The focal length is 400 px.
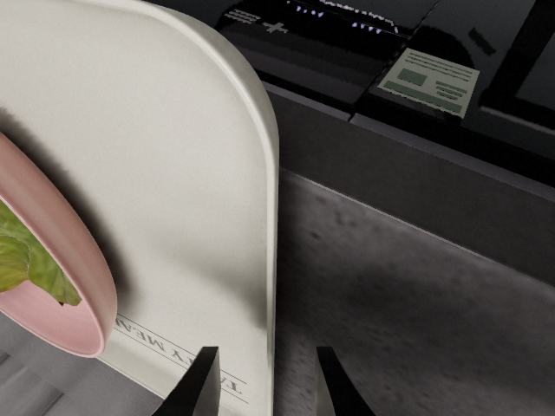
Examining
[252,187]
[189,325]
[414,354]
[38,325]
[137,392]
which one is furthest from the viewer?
[137,392]

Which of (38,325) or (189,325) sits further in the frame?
(38,325)

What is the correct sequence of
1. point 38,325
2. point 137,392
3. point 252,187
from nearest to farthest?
point 252,187 < point 38,325 < point 137,392

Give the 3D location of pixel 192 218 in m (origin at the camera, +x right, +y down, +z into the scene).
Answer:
(-0.033, 0.004, 0.154)

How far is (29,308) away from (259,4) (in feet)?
0.917

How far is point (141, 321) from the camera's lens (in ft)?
0.830

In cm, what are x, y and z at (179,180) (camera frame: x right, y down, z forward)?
(-3.5, -1.0, 14.3)

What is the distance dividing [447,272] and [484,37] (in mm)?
227

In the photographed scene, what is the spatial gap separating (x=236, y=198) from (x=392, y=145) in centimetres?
5.8

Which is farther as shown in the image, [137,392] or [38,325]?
[137,392]

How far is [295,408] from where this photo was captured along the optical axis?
0.761 ft

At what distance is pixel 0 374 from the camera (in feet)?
2.180

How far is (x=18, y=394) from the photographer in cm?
64.7

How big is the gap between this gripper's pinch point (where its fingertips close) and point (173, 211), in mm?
71

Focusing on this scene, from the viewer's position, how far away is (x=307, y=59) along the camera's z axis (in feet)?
0.753

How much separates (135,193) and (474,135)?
0.153m

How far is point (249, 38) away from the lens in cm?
23.9

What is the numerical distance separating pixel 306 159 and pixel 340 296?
0.055 metres

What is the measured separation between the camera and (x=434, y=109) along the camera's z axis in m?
0.193

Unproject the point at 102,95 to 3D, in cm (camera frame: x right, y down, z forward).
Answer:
(-6.0, -3.8, 13.5)

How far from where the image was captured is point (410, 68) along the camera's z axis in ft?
0.728

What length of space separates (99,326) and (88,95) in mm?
116

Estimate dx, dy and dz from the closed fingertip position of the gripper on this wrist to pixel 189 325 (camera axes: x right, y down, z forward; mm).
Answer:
(-45, 3, 69)

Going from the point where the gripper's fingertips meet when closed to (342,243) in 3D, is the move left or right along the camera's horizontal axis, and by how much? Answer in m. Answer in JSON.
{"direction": "right", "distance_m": 0.025}

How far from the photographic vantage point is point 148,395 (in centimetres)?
38.4

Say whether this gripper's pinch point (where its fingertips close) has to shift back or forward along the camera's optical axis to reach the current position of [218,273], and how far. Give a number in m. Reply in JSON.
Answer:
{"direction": "forward", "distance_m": 0.020}

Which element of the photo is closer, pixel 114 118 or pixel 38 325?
pixel 114 118
